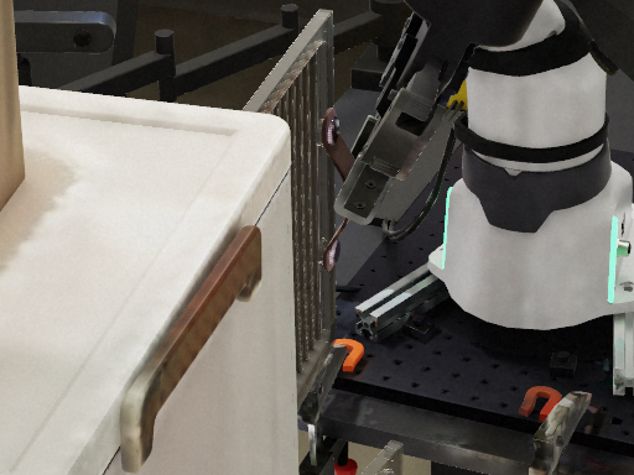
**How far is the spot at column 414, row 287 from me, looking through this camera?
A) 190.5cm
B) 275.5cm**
A

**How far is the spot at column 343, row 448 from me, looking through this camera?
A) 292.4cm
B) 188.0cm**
B

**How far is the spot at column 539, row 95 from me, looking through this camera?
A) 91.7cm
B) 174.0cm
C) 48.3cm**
B

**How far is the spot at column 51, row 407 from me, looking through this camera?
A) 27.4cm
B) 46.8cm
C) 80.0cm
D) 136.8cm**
C

